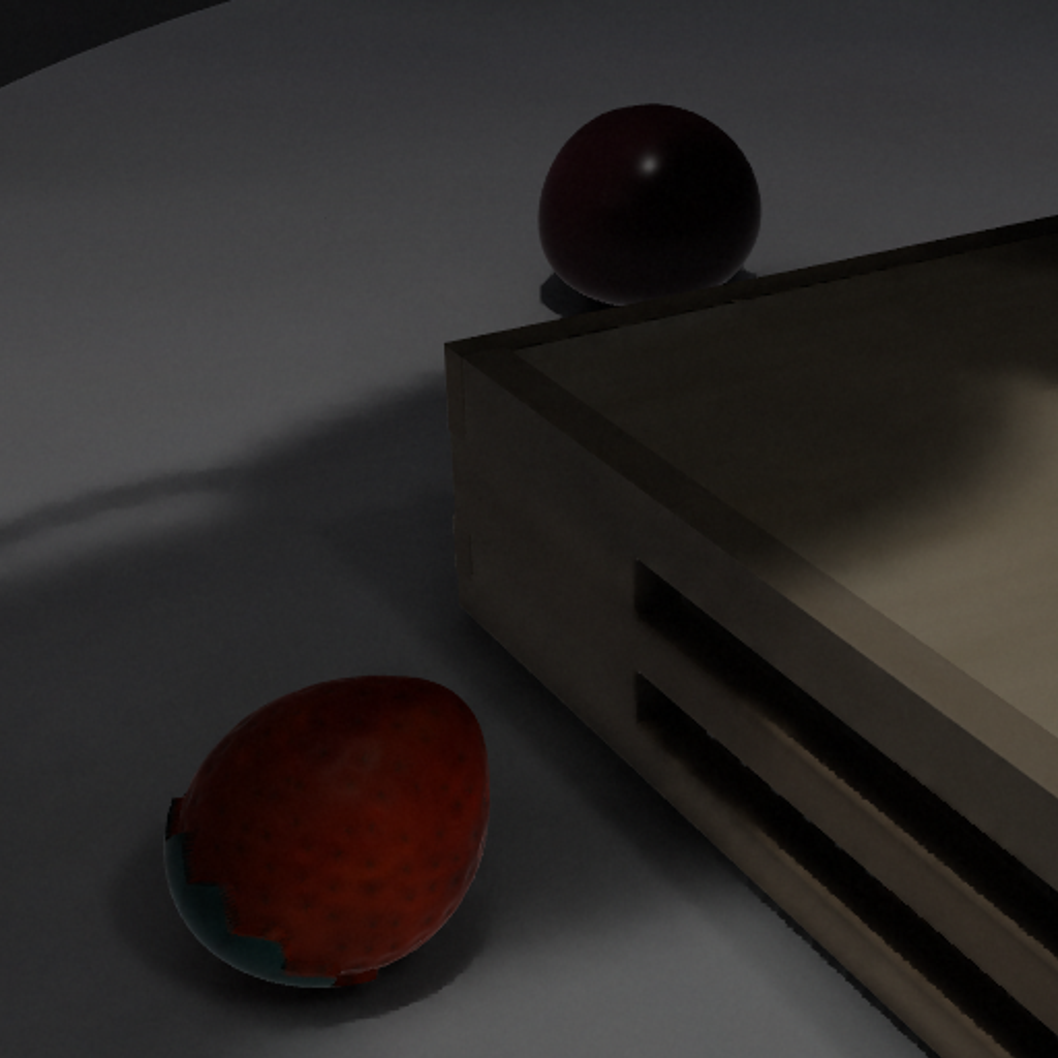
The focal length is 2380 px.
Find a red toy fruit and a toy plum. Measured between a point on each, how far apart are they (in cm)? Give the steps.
Red toy fruit: at (319, 786), depth ≈ 32.7 cm
Toy plum: at (620, 195), depth ≈ 55.9 cm
Offset in the image plane ≈ 13.1 cm
Depth offset = 55.9 − 32.7 = 23.2 cm
Total distance = √(offset in the image plane² + depth offset²) = √(13.1² + 23.2²) = 26.6 cm
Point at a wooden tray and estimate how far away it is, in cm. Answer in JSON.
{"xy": [1038, 647], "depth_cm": 31.8}
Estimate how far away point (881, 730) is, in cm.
31.8
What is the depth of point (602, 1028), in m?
0.336
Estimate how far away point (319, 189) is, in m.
0.683
